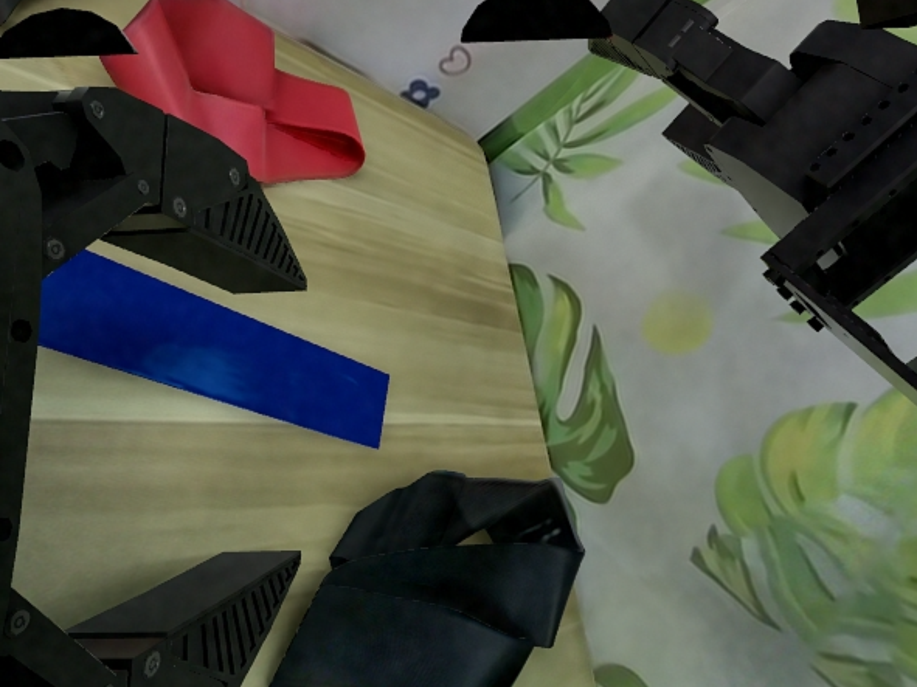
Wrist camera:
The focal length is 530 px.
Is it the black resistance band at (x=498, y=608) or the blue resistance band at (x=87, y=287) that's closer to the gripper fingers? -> the blue resistance band
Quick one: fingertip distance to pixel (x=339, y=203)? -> 20.9 cm
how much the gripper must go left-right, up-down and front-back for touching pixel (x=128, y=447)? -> left 8.0 cm; down 1.4 cm; forward 2.5 cm
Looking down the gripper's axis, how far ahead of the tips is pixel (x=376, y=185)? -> 17.9 cm
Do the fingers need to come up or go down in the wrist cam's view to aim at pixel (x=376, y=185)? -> up
